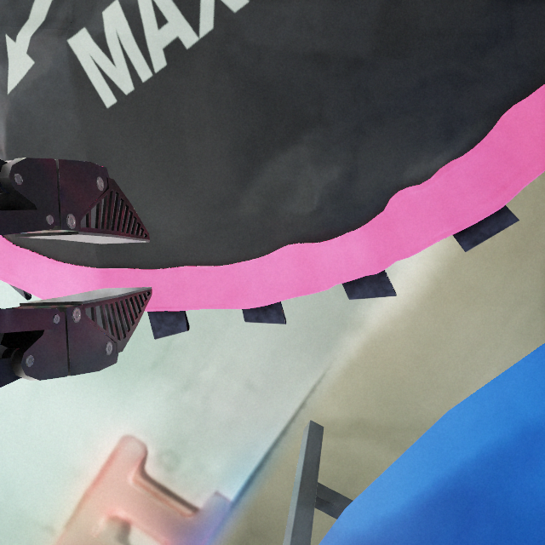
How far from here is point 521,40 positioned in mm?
192

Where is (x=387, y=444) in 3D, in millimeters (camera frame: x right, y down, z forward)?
(286, 428, 942)

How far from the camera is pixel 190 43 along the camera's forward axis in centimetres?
21.5

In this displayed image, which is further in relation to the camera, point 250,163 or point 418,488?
point 418,488

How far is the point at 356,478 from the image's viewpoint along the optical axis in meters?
1.003

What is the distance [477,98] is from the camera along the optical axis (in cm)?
20.9

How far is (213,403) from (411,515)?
2.666ft

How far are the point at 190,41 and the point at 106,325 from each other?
0.544ft

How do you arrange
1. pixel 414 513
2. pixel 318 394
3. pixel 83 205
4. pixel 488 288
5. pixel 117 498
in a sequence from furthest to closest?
pixel 117 498 → pixel 318 394 → pixel 488 288 → pixel 414 513 → pixel 83 205

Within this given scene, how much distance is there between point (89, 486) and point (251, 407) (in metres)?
0.715

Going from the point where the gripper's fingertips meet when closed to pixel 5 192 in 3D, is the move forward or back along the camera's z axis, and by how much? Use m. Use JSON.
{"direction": "back", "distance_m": 0.095}

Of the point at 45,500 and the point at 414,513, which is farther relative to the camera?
the point at 45,500

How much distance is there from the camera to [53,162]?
0.411 feet

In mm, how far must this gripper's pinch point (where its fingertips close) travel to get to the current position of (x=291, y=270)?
117

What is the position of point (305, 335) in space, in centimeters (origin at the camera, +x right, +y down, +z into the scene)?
(7.6, 14.8, 87.8)

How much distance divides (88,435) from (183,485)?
331 mm

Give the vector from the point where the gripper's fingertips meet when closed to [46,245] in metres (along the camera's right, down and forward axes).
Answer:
(-0.099, -0.017, 0.094)

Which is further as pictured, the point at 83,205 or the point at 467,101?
the point at 467,101

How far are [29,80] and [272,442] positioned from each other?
981 millimetres

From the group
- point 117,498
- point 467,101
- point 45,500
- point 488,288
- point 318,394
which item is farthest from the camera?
point 45,500

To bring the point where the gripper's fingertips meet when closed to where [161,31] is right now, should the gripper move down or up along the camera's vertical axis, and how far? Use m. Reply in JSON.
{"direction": "up", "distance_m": 0.133}

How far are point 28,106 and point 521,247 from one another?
2.570 feet

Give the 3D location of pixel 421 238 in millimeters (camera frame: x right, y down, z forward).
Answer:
(97, -22, 245)

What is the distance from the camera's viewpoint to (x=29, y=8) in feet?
0.775

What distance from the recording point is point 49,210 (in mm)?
121

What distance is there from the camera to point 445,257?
29.41 inches

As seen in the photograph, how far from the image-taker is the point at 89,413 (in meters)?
1.130
